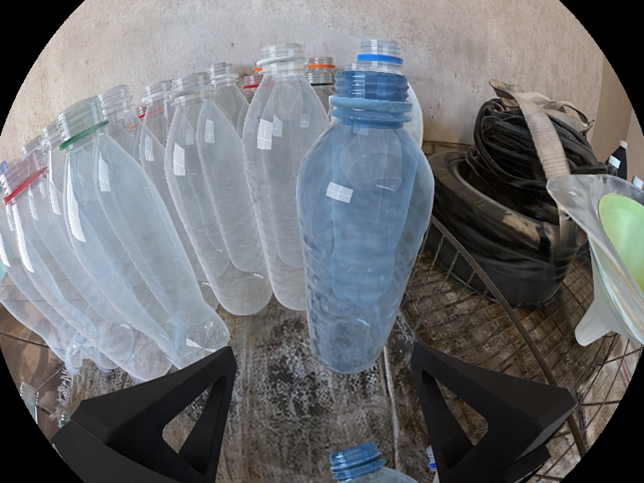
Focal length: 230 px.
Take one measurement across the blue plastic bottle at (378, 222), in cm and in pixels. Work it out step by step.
Real size ≈ 5.2 cm
Opposite edges: (299, 222), (429, 222)
Size in pixels = 429 − 299 = 130 px
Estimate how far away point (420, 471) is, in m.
0.101
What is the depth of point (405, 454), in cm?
11.5
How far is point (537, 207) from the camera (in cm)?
18.8
